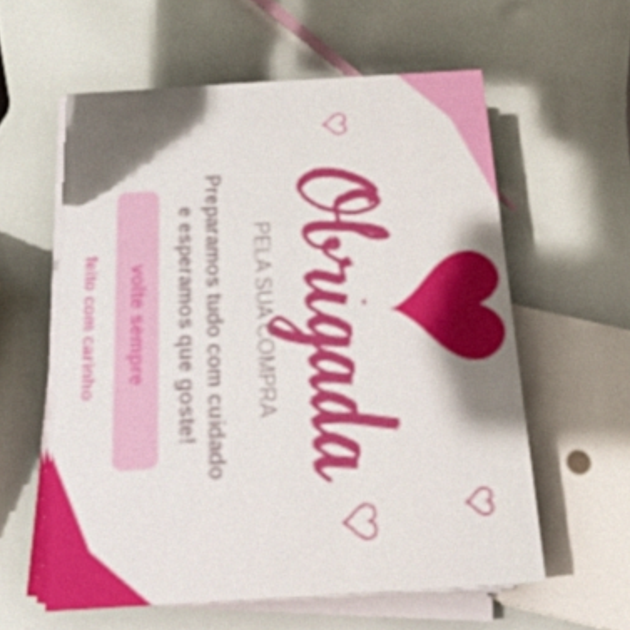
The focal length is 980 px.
dist the large thank you cards at (296, 458) to pixel (388, 348) in inches? -> 0.8 inches
How far does pixel (59, 89) lie from the point of view of this shot in inches? -> 7.4 inches
please estimate depth for the large thank you cards at (296, 458)
Give it in inches. -> 5.7 inches
Of pixel (532, 49) and pixel (475, 450), which has the smaller depth? -> pixel (475, 450)
